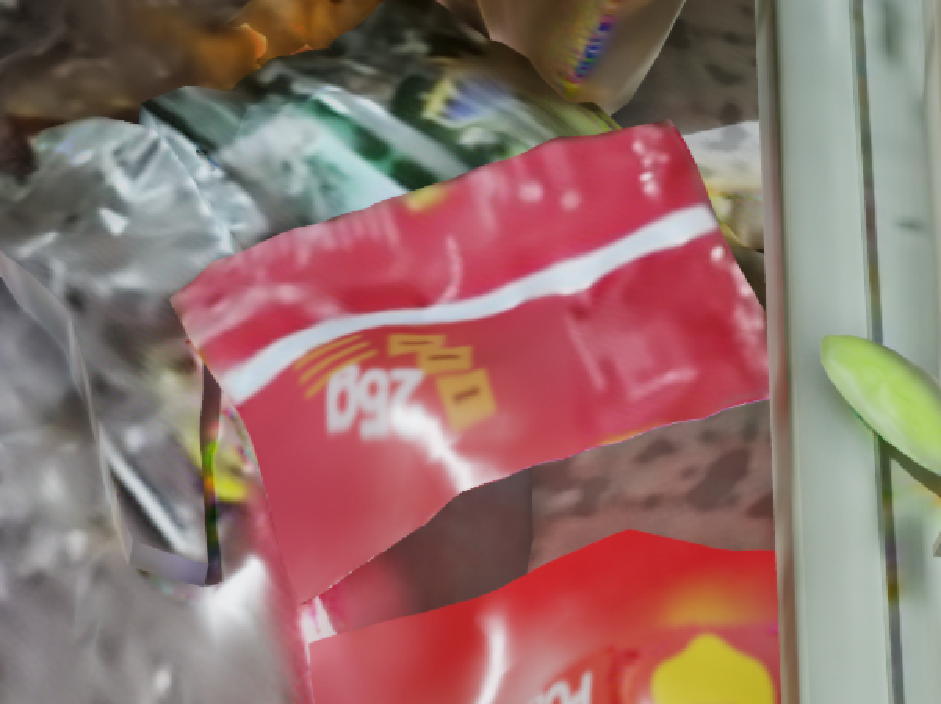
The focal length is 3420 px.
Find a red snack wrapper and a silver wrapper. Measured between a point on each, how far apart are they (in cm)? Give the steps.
Red snack wrapper: pixel (509, 354), depth ≈ 96.1 cm
Silver wrapper: pixel (88, 227), depth ≈ 102.6 cm
Difference across the image ≈ 13.4 cm
Depth difference = 102.6 - 96.1 = 6.5 cm
Total distance = √(difference across the image² + depth difference²) = √(13.4² + 6.5²) = 14.9 cm
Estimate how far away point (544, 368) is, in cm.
95.8
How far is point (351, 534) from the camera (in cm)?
95.2
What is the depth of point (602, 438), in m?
0.942
